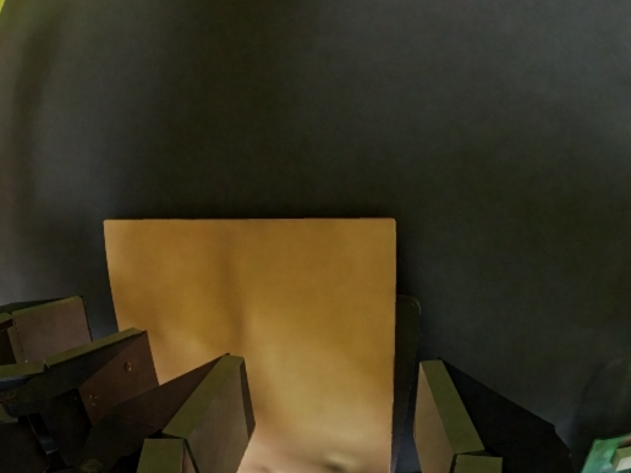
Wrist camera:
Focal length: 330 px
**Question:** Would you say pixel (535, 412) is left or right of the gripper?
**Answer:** Right

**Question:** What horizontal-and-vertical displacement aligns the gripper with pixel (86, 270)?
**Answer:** Left 14.4cm; up 1.9cm

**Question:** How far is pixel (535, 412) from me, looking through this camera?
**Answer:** Around 9.9cm

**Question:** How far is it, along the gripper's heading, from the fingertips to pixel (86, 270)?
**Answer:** Around 5.2cm

